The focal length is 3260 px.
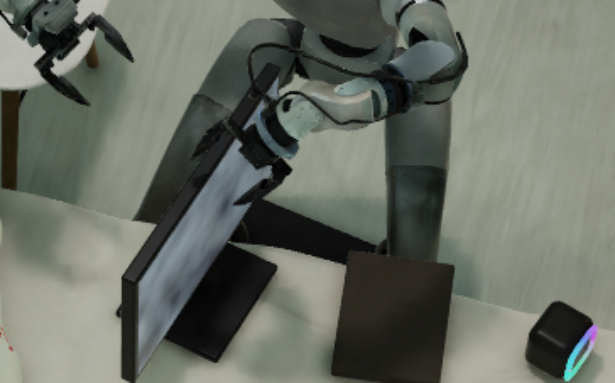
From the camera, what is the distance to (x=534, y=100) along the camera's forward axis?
208.13 inches

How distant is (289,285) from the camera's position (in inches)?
178.12

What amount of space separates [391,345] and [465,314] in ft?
0.414

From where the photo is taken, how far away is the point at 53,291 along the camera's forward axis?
4500mm

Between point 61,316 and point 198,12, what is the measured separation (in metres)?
1.006

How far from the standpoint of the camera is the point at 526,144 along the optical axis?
206.14 inches

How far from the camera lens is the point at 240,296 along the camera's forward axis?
4495 millimetres

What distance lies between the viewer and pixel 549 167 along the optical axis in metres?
5.212

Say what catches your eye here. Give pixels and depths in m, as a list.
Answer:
- dark brown rectangular slab (399,336): 4.461 m
- small speaker (573,336): 4.406 m

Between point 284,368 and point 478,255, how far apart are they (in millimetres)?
740

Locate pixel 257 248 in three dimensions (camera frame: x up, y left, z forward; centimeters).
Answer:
(-8.0, 7.0, 455.9)

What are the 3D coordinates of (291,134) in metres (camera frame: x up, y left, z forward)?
(0.073, 0.020, 4.139)

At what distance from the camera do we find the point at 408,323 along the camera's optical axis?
4474 mm

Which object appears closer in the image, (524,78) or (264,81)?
(264,81)

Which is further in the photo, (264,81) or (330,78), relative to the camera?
(330,78)

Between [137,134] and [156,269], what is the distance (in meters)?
1.016

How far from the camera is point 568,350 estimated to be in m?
4.396
